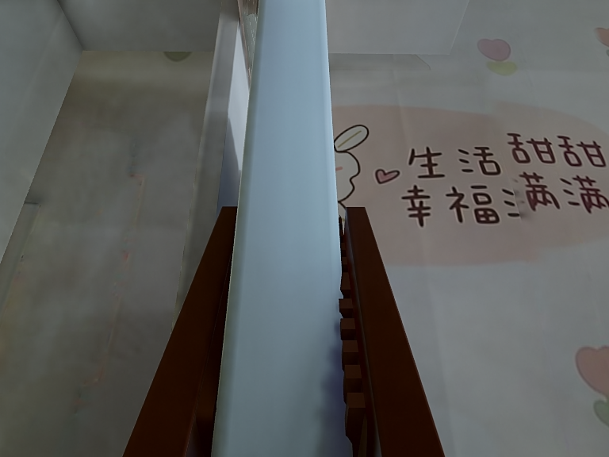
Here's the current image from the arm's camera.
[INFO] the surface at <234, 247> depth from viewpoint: 6 centimetres.
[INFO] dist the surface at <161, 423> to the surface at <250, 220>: 3 centimetres.
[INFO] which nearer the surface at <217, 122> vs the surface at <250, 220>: The surface at <250, 220>.
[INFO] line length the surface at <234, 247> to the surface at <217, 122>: 10 centimetres.
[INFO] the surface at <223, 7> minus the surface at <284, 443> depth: 13 centimetres.
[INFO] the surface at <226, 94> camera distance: 16 centimetres.
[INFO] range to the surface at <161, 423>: 5 centimetres.
